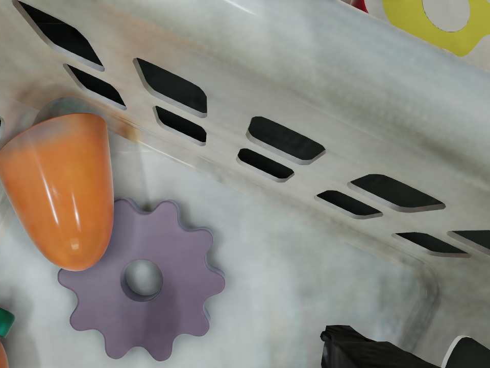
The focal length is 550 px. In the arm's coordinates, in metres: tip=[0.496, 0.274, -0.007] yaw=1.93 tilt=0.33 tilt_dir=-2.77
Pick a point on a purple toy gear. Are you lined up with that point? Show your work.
Purple toy gear: pixel (115, 311)
Spot straight below the gripper: (189, 278)
Error right in the picture ≈ -0.023 m
Error up in the picture ≈ -0.011 m
Picture right, in the arm's axes = (cos(yaw), sin(yaw)) = (cos(1.93), sin(1.93)) = (-0.352, 0.936)
Picture up, in the arm's axes = (-sin(yaw), cos(yaw)) = (-0.936, -0.352)
Move = error right × picture right + error up × picture up = -0.023 × (-0.352, 0.936) + (-0.011) × (-0.936, -0.352) = (0.018, -0.018) m
New position = tip + move = (0.496, 0.274) + (0.018, -0.018) = (0.514, 0.256) m
Distance to move = √(0.018² + (-0.018)²) = 0.025 m
Lined up (within 0.02 m)? 0.025 ≥ 0.02, so no
